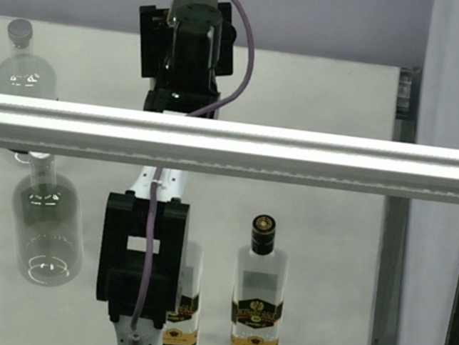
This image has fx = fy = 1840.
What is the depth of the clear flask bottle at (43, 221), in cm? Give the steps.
Actual span: about 9.1 cm
Edge pixels: (12, 224), (81, 219)
Apparent span = sqrt((81 - 12)^2 + (224 - 219)^2) = 69 px
Distance = focal length * actual span / apparent span = 1840 * 9.1 / 69 = 242.7 cm
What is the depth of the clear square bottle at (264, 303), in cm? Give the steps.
Actual span: about 6.6 cm
Edge pixels: (231, 300), (283, 306)
Apparent span = sqrt((283 - 231)^2 + (306 - 300)^2) = 52 px
Distance = focal length * actual span / apparent span = 1840 * 6.6 / 52 = 233.5 cm
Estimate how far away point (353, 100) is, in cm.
275.2
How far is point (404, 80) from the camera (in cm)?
280.3
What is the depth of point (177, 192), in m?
2.053
